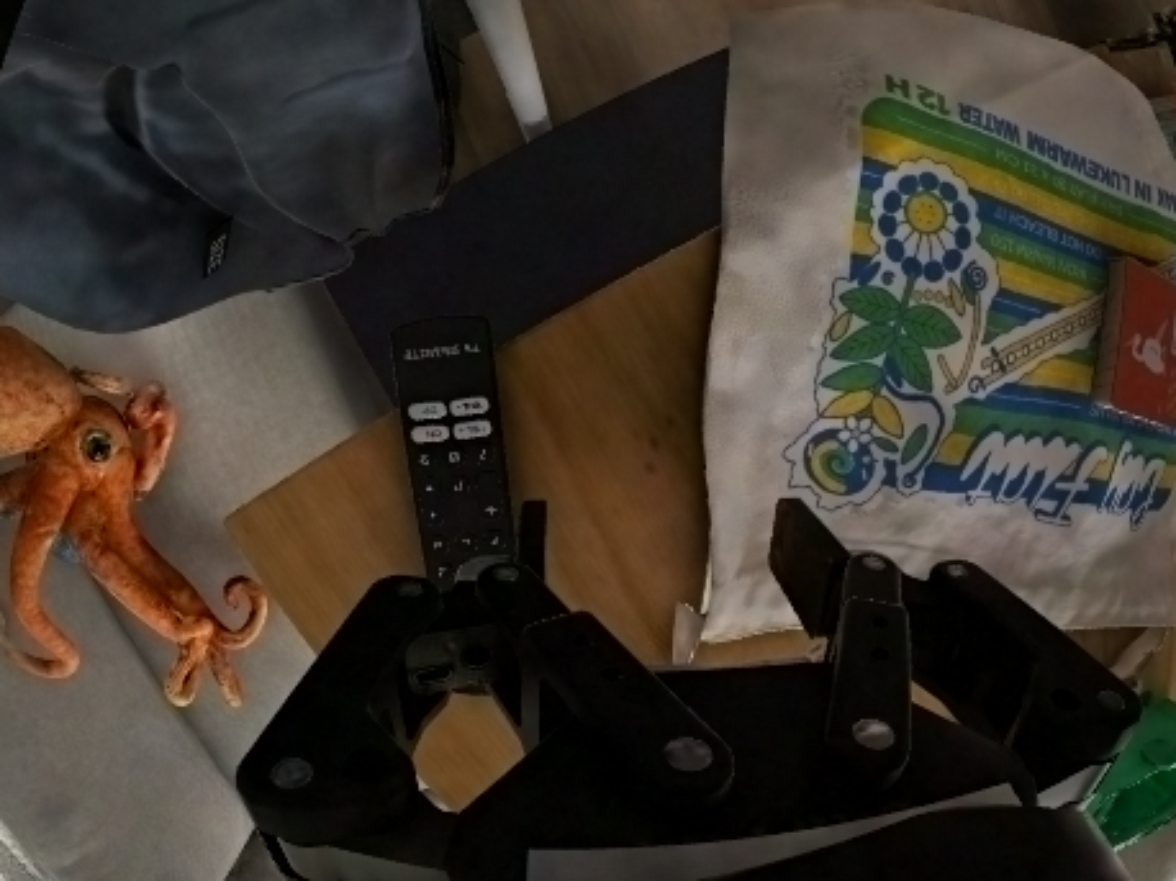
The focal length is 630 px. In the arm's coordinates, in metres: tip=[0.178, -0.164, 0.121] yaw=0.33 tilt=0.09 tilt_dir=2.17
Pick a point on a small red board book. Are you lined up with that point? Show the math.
Small red board book: pixel (1161, 312)
Where the gripper would land: (634, 450)
Error right in the picture ≈ 0.264 m
Error up in the picture ≈ 0.074 m
Picture right, in the arm's axes = (cos(yaw), sin(yaw)) = (cos(0.33), sin(0.33)) = (0.946, 0.324)
Picture up, in the arm's axes = (-sin(yaw), cos(yaw)) = (-0.324, 0.946)
Move = error right * picture right + error up * picture up = 0.264 * (0.946, 0.324) + 0.074 * (-0.324, 0.946) = (0.226, 0.156) m
New position = tip + move = (0.178, -0.164) + (0.226, 0.156) = (0.404, -0.008) m
Length of the move = sqrt(0.226^2 + 0.156^2) = 0.275 m
Lined up (within 0.02 m)? 0.275 >= 0.02, so no
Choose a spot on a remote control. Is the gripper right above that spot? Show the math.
Remote control: pixel (445, 366)
Where the gripper would land: (634, 450)
Error right in the picture ≈ -0.070 m
Error up in the picture ≈ 0.034 m
Picture right, in the arm's axes = (cos(yaw), sin(yaw)) = (cos(0.33), sin(0.33)) = (0.946, 0.324)
Picture up, in the arm's axes = (-sin(yaw), cos(yaw)) = (-0.324, 0.946)
Move = error right * picture right + error up * picture up = -0.070 * (0.946, 0.324) + 0.034 * (-0.324, 0.946) = (-0.077, 0.009) m
New position = tip + move = (0.178, -0.164) + (-0.077, 0.009) = (0.101, -0.155) m
Length of the move = sqrt((-0.077)^2 + 0.009^2) = 0.078 m
Lined up (within 0.02 m)? 0.078 >= 0.02, so no
